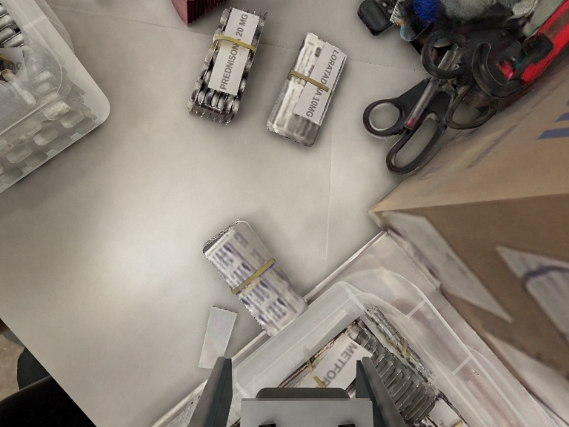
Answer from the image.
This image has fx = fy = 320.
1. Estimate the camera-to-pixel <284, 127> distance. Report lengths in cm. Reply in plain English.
Maybe 29.4 centimetres.
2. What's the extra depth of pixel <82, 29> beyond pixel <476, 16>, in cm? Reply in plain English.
Roughly 5.2 centimetres farther from the camera.
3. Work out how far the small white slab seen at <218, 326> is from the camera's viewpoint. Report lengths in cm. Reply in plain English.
That's 29.9 centimetres.
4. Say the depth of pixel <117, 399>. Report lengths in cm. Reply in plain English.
Its depth is about 29.5 centimetres.
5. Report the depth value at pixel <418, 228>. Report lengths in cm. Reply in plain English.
Roughly 23.2 centimetres from the viewpoint.
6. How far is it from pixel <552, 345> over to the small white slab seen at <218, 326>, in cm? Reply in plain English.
Straight line: 24.5 centimetres.
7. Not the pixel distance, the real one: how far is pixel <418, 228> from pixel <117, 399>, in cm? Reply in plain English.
About 30.0 centimetres apart.
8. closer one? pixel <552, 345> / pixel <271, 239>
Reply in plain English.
It's pixel <552, 345>.
